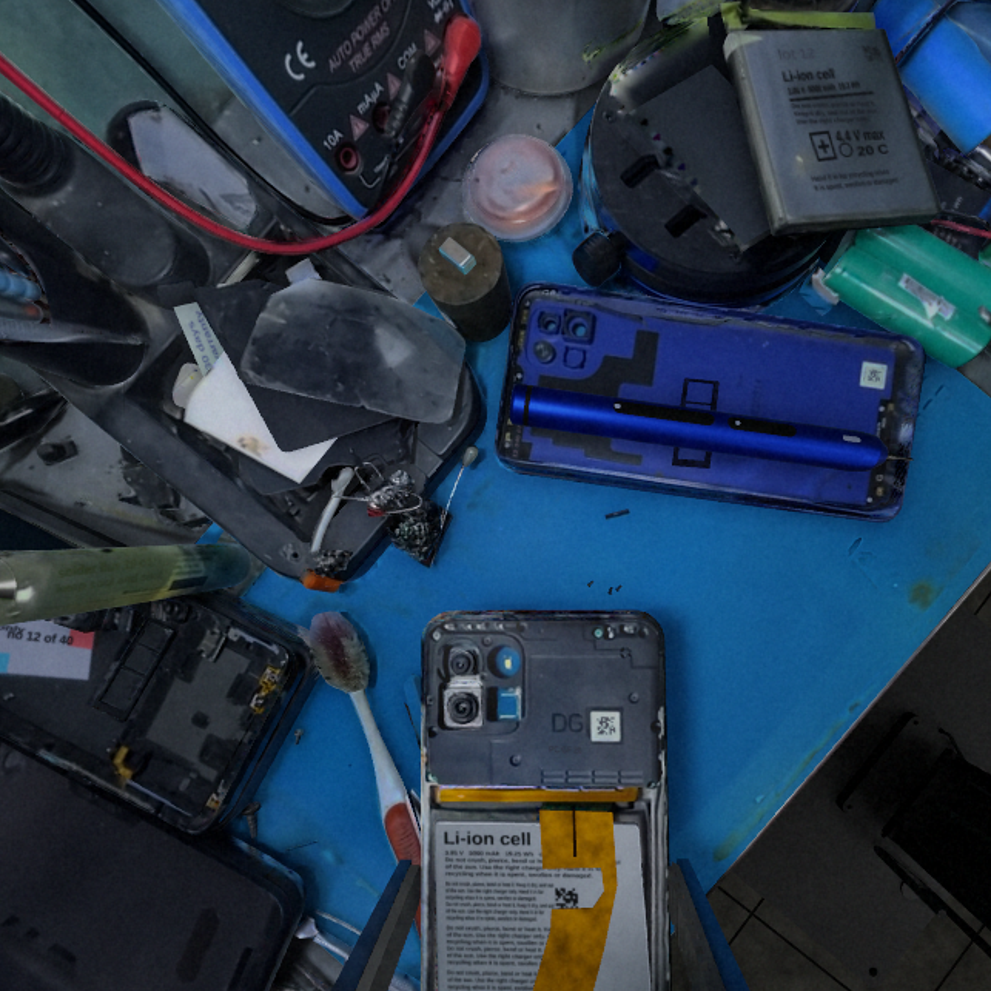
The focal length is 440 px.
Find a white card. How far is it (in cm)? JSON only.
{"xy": [224, 412], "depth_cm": 16.1}
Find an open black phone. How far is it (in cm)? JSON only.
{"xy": [550, 845], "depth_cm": 13.1}
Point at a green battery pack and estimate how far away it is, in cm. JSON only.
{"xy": [897, 295], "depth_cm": 17.8}
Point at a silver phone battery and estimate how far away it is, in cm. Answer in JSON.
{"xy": [836, 161], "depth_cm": 15.7}
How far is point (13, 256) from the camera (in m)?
0.133
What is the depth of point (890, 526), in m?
0.194
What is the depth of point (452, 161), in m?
0.201
